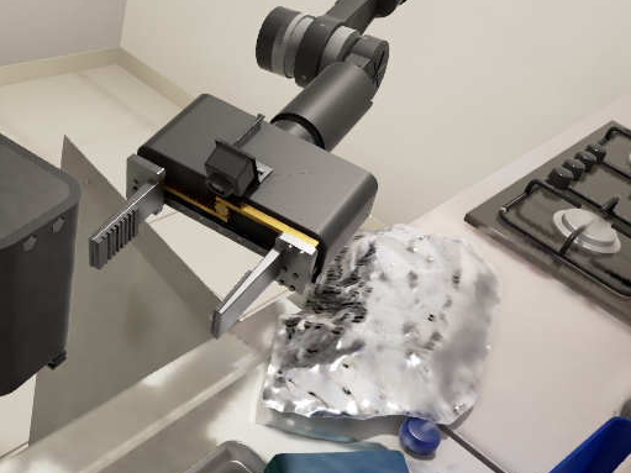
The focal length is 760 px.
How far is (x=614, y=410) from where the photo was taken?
2.492ft

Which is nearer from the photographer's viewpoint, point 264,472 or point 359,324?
point 264,472

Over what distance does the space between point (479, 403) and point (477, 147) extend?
5.377 ft

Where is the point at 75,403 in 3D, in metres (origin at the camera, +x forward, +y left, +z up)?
(1.075, 0.343, -0.239)

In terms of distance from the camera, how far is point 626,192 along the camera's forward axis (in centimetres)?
116.2

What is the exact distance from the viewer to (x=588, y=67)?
2.008 meters

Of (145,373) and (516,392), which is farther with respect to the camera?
(145,373)

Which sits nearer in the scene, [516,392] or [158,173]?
[158,173]

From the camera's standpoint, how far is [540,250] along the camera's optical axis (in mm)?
947

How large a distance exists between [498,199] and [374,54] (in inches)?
18.28

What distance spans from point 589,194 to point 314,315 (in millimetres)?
584

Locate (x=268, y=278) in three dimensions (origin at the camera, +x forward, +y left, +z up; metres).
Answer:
(0.461, 0.029, -0.025)

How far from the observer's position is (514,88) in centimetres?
214.2

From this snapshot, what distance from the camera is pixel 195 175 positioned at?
482mm

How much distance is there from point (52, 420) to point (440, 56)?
1559mm

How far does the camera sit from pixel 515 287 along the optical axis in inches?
34.95

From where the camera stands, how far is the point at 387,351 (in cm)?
67.4
